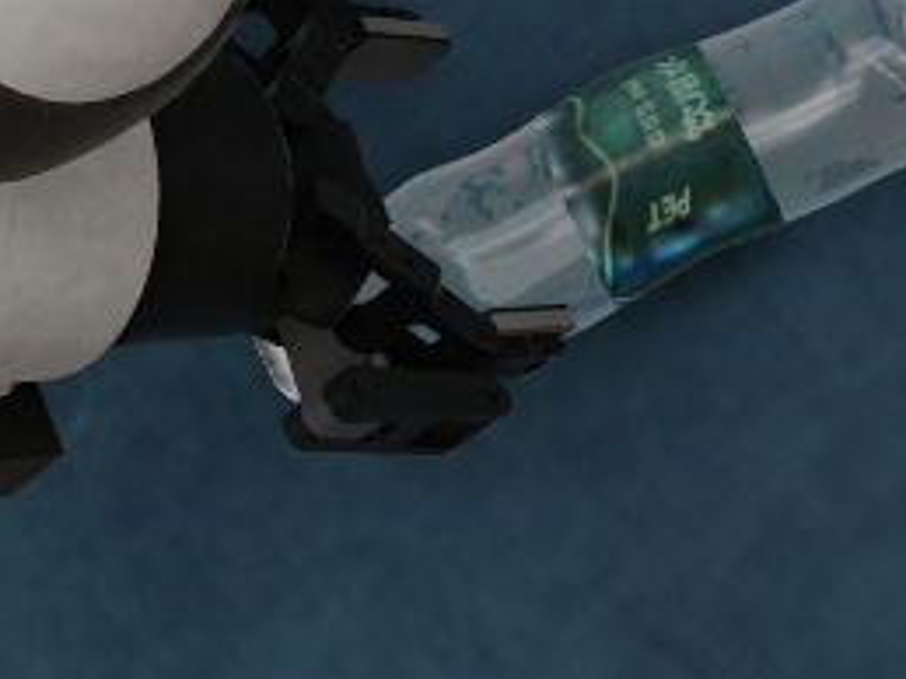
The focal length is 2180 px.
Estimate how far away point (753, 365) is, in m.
0.689
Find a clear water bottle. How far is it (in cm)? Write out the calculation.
Location: (683, 162)
Opposite edges: (632, 63), (723, 248)
Size in the image = √((723 - 632)² + (248 - 63)²) = 206 px
Actual size ≈ 6.2 cm
Distance from the camera = focal length · actual size / size in the image = 2180 · 6.2 / 206 = 65.6 cm
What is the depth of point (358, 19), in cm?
60.0
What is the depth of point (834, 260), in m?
0.690
